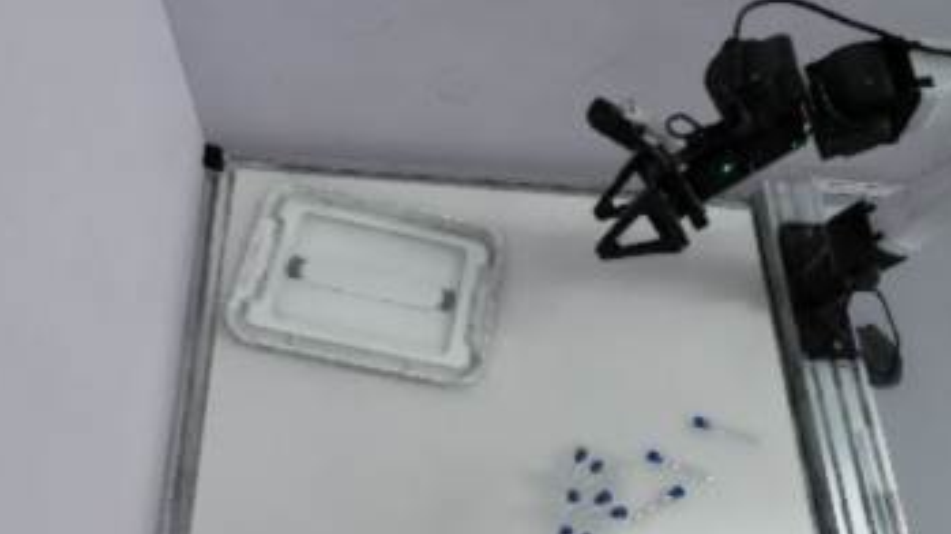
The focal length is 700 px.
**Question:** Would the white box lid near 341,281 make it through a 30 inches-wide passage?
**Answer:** yes

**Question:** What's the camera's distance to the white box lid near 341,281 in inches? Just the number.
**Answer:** 33.0

